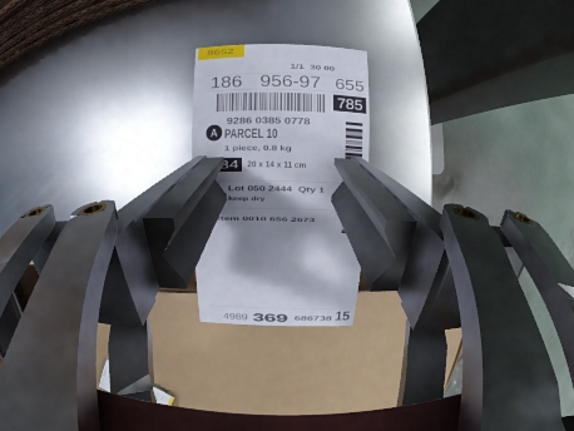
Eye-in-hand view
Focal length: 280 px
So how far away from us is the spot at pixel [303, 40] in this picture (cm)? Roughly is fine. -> 11 cm
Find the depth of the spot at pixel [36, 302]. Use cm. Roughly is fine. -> 2 cm
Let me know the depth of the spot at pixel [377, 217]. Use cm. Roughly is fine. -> 6 cm
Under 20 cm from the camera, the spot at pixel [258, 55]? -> Yep
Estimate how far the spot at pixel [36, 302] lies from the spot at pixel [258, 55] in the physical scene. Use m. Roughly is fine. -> 0.12 m
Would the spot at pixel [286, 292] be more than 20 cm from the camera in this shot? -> Nope
